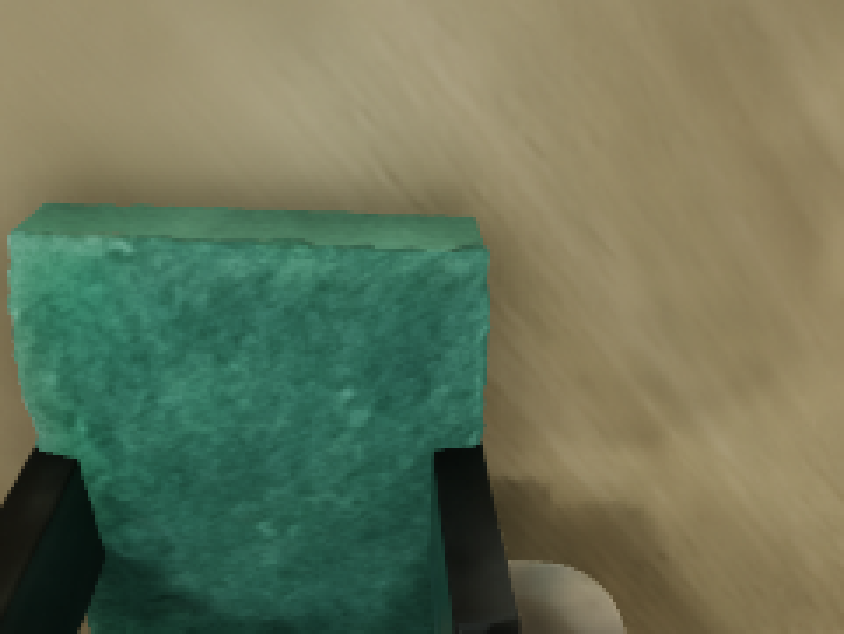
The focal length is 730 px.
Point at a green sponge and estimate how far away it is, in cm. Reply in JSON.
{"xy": [278, 478], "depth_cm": 10.0}
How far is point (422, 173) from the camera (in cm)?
9.6
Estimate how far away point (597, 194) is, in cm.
9.7
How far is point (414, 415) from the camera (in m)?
0.097
